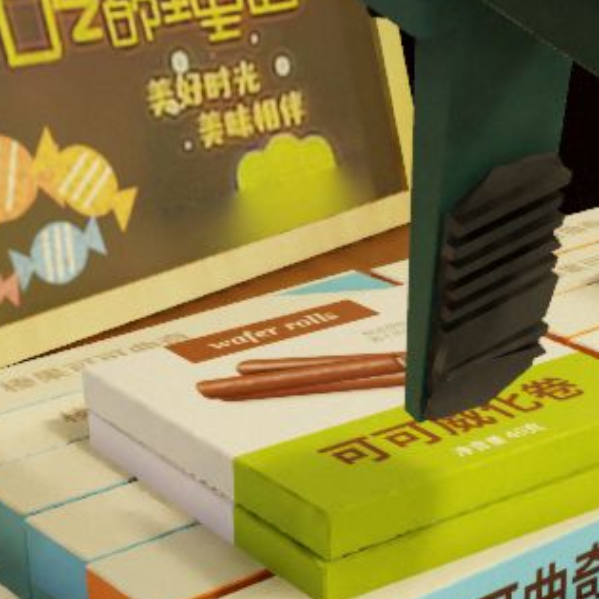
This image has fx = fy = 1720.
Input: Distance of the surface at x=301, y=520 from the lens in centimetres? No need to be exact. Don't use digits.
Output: thirty-four centimetres
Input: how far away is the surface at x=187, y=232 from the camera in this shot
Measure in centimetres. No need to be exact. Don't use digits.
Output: sixty-seven centimetres
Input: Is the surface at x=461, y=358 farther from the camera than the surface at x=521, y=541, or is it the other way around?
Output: the surface at x=521, y=541
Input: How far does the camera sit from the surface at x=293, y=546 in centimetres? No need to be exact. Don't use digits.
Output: thirty-four centimetres
